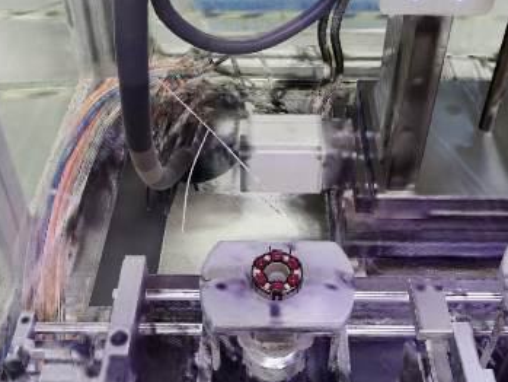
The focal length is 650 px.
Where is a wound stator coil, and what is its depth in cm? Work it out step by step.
Position in the image: (265, 267)
Endpoints: (250, 270), (302, 278)
Apparent span = √((302 - 250)² + (278 - 270)²) = 53 px
Actual span ≈ 2.7 cm
Depth = focal length · actual span / apparent span = 650 · 2.7 / 53 = 33.1 cm
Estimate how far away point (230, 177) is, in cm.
86.5
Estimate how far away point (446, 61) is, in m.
0.935
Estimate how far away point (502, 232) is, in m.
0.684
